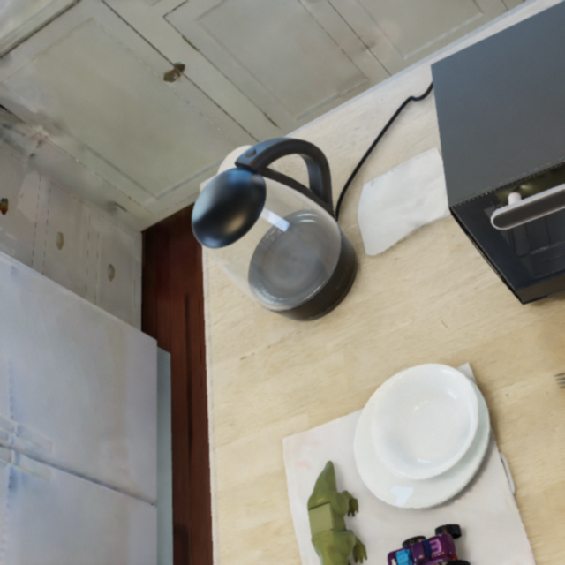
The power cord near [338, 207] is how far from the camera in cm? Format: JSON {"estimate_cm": 131.1}
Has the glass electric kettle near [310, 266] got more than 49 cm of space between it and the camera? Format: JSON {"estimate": true}
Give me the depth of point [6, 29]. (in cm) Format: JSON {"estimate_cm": 227.8}
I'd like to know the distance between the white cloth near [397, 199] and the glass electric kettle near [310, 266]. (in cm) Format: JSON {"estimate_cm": 16.7}
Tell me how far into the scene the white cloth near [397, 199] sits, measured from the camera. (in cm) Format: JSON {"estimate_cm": 123.2}
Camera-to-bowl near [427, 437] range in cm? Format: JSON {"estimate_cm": 104.9}
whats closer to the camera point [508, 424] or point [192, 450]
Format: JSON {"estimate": "point [508, 424]"}
